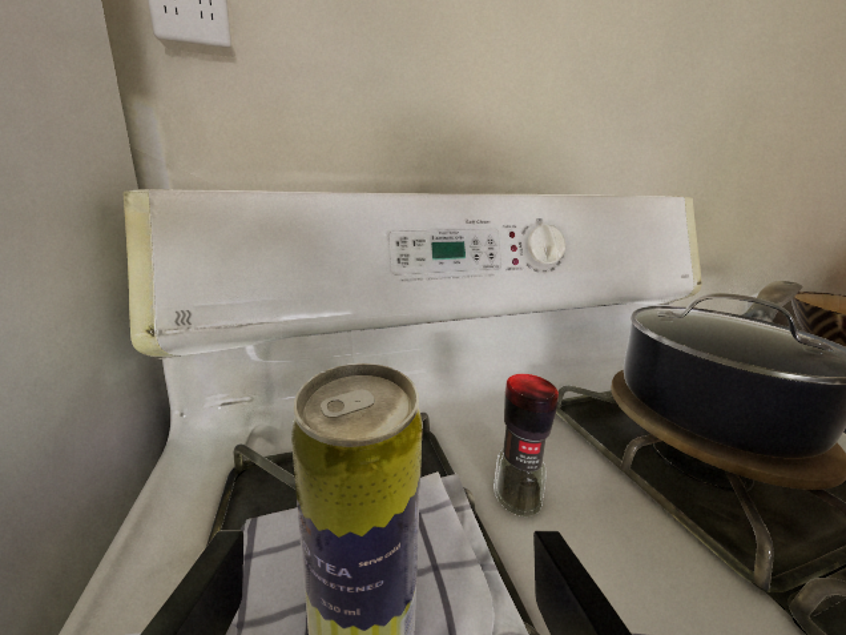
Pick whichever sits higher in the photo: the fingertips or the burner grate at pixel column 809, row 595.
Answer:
the fingertips
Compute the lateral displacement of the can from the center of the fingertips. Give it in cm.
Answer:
left: 1.1 cm
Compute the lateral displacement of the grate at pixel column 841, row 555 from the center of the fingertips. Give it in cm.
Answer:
right: 34.8 cm
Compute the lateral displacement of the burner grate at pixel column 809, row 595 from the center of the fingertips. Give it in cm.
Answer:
right: 27.5 cm
